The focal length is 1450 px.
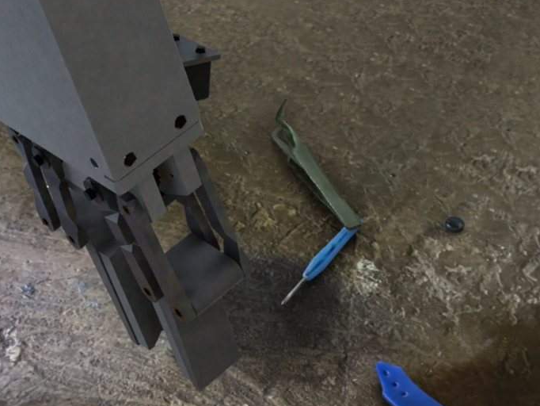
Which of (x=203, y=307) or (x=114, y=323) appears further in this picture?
(x=114, y=323)

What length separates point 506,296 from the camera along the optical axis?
0.756 meters

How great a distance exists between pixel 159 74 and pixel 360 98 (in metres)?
0.404

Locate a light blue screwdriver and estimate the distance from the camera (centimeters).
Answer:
[319, 262], 75.3 centimeters

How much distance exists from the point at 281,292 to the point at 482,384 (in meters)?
0.113

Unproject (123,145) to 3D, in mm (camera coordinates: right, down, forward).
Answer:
(-49, -19, 487)

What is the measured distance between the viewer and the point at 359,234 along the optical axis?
2.569 ft

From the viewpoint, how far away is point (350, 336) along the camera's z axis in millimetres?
724

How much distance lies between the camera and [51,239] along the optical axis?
771 mm

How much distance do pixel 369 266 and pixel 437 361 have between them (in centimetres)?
7.3

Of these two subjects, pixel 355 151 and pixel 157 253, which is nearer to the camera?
pixel 157 253

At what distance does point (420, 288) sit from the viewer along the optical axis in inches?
29.74

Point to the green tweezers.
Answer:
(296, 156)

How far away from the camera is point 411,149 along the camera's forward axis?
2.767 feet

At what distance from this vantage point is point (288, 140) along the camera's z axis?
82.2 centimetres

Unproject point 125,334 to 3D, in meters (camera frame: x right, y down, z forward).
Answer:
(-0.071, 0.065, 0.717)

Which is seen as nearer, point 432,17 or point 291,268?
point 291,268

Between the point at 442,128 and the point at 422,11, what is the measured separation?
0.128m

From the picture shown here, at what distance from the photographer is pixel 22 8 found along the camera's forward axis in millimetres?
457
